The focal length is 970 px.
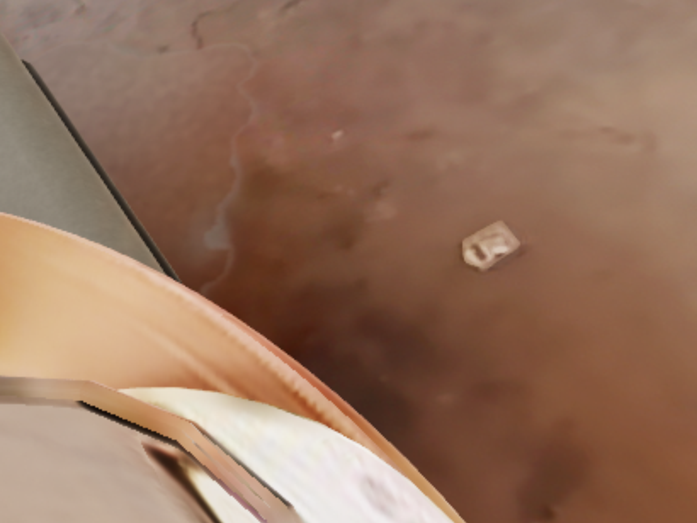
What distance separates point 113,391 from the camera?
157 mm

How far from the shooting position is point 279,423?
0.655 ft

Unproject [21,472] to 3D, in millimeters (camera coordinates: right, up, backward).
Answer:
(-62, -40, -178)

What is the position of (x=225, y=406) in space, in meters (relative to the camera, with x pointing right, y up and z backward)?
(-0.026, -0.031, -0.204)

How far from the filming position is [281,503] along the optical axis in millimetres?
141

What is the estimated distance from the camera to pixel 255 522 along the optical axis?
0.479 ft

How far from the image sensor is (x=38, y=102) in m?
0.782

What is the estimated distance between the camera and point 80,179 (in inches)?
28.37

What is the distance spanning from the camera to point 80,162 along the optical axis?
0.741m

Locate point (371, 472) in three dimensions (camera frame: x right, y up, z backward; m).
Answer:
(0.004, -0.041, -0.190)

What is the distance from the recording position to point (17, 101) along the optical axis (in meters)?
0.771

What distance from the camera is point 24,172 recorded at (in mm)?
720
